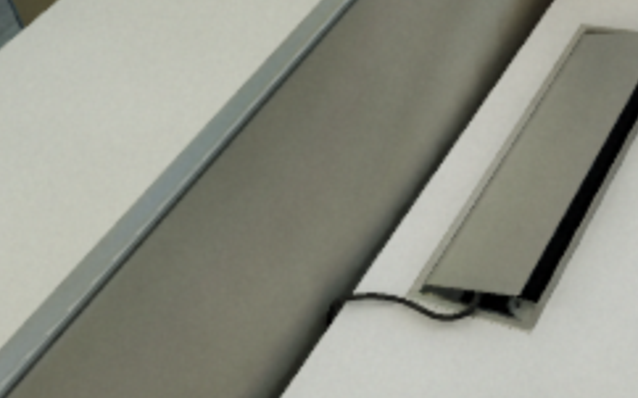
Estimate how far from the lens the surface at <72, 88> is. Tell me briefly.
Roughly 5.1 feet from the viewpoint.

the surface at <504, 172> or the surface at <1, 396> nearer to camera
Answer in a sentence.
The surface at <1, 396> is nearer the lens.

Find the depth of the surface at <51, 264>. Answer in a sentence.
The depth is 4.2 feet.

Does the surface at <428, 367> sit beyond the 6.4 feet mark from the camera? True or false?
false

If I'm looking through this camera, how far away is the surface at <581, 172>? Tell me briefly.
Looks like 3.8 feet.

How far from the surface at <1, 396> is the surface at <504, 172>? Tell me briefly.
2.1 feet or so.

